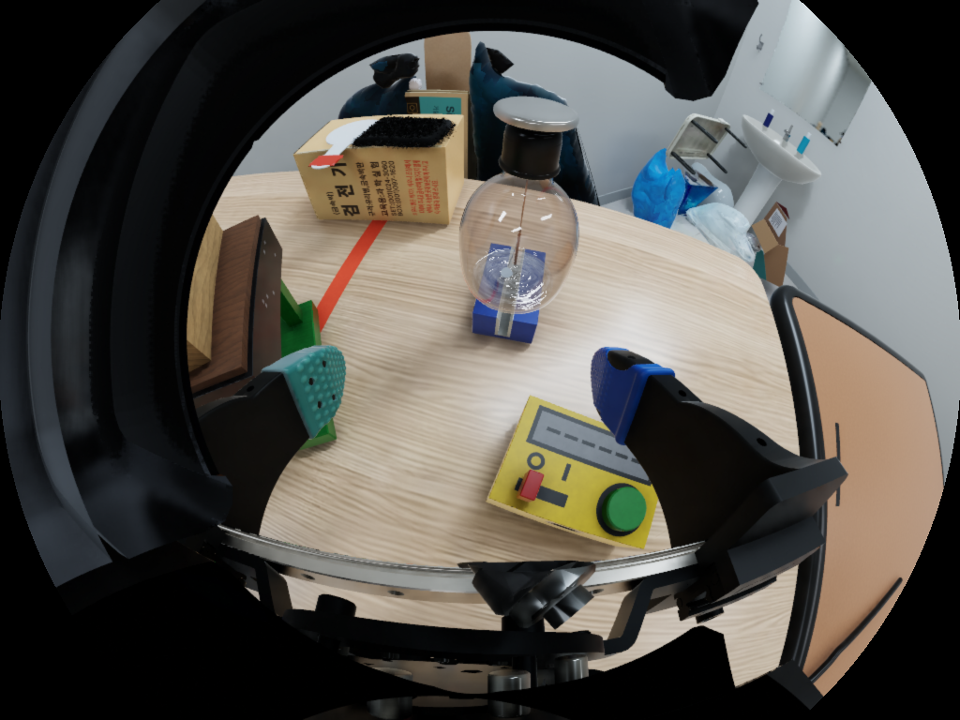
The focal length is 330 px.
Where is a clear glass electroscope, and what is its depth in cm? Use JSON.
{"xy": [499, 243], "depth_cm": 19.4}
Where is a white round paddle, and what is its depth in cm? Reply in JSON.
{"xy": [340, 144], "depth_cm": 26.7}
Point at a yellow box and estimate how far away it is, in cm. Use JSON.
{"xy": [604, 486], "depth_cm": 18.3}
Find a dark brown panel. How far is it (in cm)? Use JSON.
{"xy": [235, 357], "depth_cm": 12.8}
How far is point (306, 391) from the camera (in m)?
0.100
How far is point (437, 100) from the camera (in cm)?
35.9
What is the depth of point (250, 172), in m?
0.594
